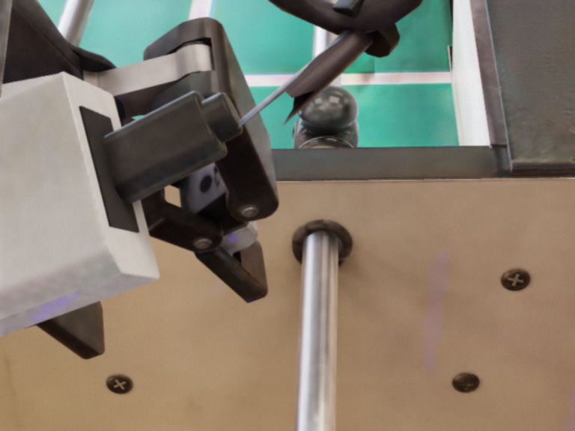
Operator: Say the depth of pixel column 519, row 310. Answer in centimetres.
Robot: ~61.6 centimetres.
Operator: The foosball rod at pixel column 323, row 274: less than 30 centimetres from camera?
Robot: No.
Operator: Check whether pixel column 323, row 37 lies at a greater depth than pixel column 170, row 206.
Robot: Yes.
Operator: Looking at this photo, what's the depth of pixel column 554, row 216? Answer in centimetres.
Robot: ~58.4 centimetres.
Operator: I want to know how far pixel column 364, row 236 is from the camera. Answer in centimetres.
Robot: ~59.4 centimetres.
